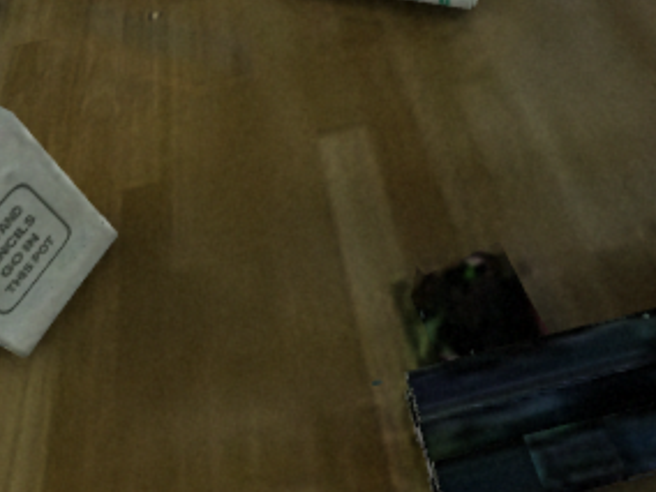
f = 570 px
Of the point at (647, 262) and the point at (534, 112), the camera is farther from the point at (534, 112).
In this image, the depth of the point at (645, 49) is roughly 30 cm.
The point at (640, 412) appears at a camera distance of 19 cm.
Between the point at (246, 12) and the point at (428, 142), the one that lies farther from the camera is the point at (246, 12).
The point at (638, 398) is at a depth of 20 cm.
